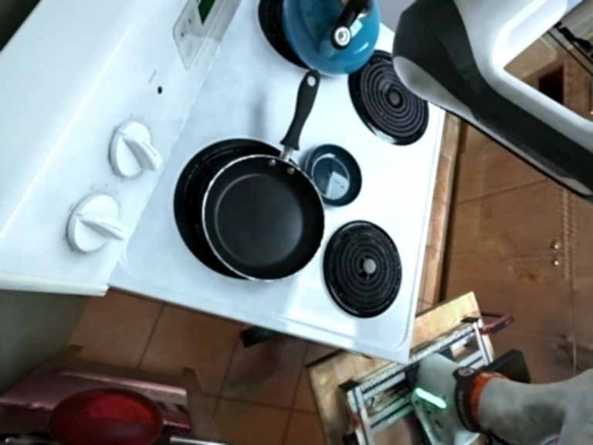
The z-distance from the camera to the spot at (93,32) is 21.4 centimeters.
The z-distance from the camera to the black frying pan at (263,205) is 49.2 centimeters.
The z-distance from the camera to the blue kettle at (309,34) is 51.1 centimeters.
The z-distance from the camera to the dark teal dish at (326,168) is 57.0 centimeters.
The z-distance from the camera to the stove burner at (394,98) is 67.6 centimeters.
